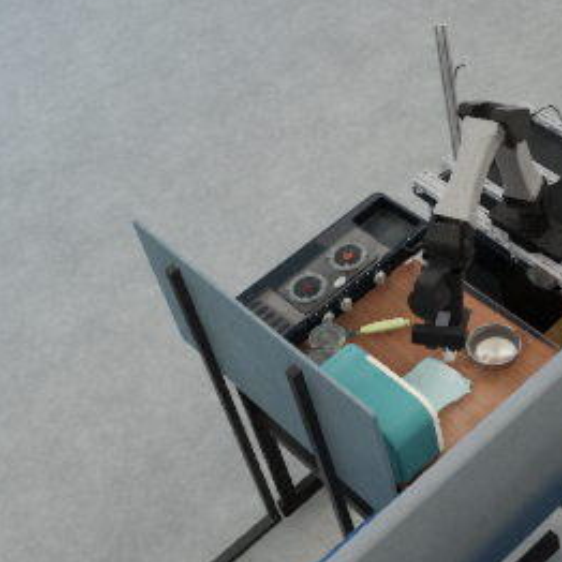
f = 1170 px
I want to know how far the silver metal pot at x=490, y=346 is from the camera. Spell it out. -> Seven feet.
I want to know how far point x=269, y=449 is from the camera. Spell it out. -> Nine feet.
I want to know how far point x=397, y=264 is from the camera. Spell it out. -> Eight feet.
